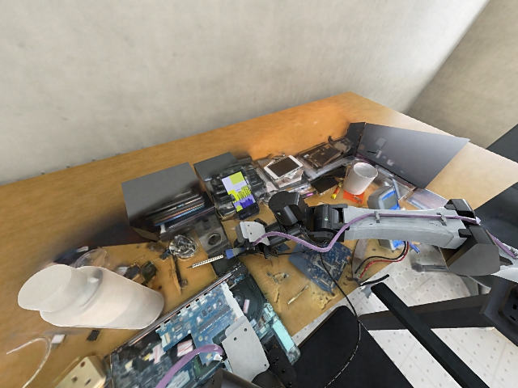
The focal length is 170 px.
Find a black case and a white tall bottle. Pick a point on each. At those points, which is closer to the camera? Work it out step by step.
Black case: at (222, 200), depth ≈ 54.3 cm
White tall bottle: at (101, 295), depth ≈ 23.9 cm
Comparison: 23.9 < 54.3
Answer: white tall bottle
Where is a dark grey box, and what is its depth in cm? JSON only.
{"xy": [147, 200], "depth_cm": 52.2}
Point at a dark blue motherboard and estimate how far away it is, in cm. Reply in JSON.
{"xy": [312, 263], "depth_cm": 48.3}
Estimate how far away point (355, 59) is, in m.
1.197
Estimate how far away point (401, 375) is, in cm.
60.4
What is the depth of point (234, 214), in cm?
58.4
